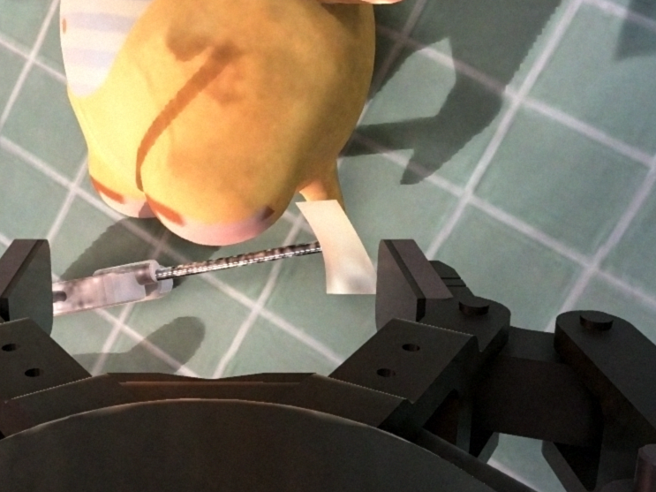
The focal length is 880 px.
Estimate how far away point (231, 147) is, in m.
0.23
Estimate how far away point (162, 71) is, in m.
0.24
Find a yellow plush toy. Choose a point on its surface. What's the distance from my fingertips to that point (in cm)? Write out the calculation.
Where the fingertips would meet: at (214, 278), depth ≈ 19.5 cm
Yellow plush toy: at (254, 113), depth ≈ 23.2 cm
Forward = object depth - fingertip depth = 23.2 - 19.5 = 3.7 cm
Right of the fingertips ≈ 1.0 cm
Down from the fingertips ≈ -4.0 cm
Straight-line distance = √(forward² + right² + down²) = √(3.7² + 1.0² + (-4.0)²) = 5.5 cm
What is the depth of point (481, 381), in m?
0.14
